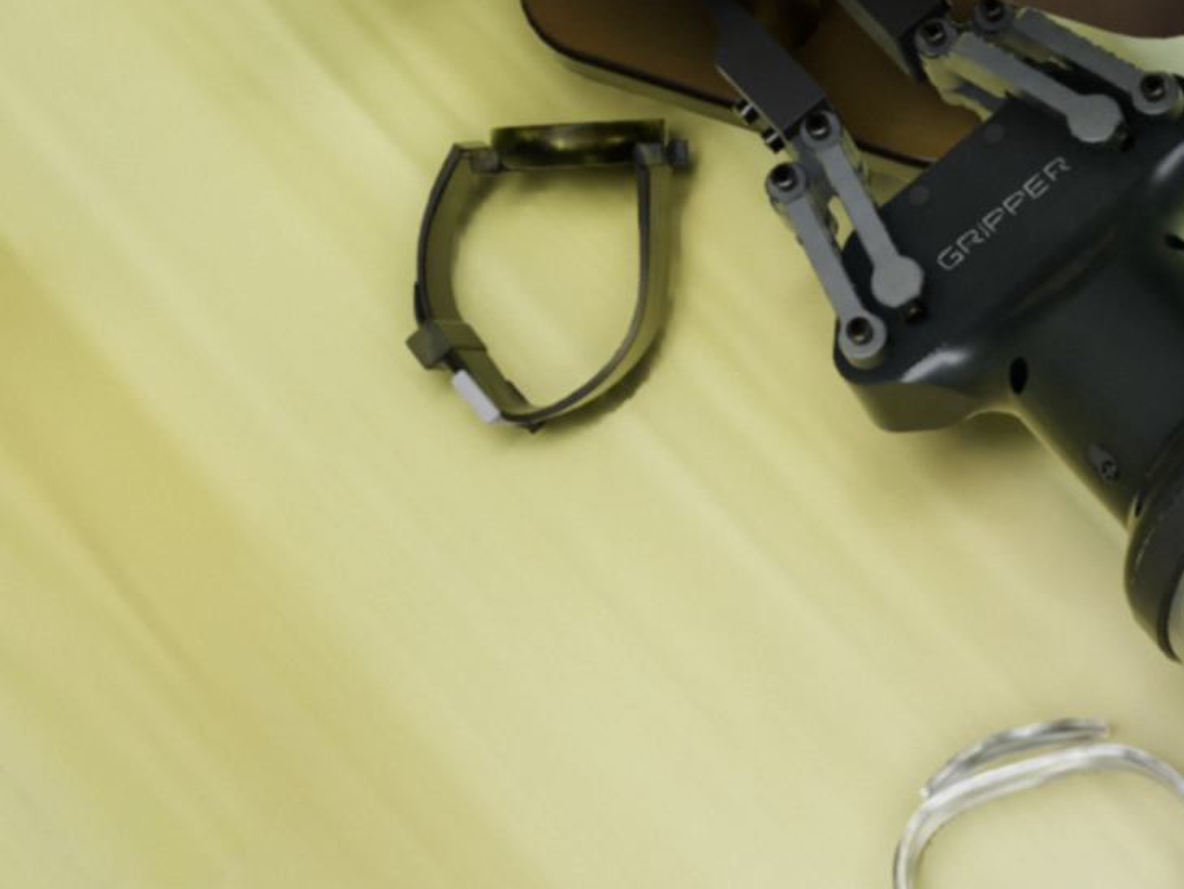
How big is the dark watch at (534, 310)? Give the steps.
Physical size ≈ 6.7 cm
Opposite edges: (517, 427), (564, 123)
Size in pixels = √((564 - 517)² + (427 - 123)²) = 308 px
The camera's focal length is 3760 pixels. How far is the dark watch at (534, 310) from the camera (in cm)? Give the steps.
Distance from the camera = focal length · physical size / size in pixels = 3760 · 6.7 / 308 = 81.8 cm
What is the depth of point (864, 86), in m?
0.834
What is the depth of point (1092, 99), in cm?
76.1
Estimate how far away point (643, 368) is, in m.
0.834
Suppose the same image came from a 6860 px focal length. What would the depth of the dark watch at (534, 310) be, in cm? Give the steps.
Distance from the camera = focal length · physical size / size in pixels = 6860 · 6.7 / 308 = 149.2 cm
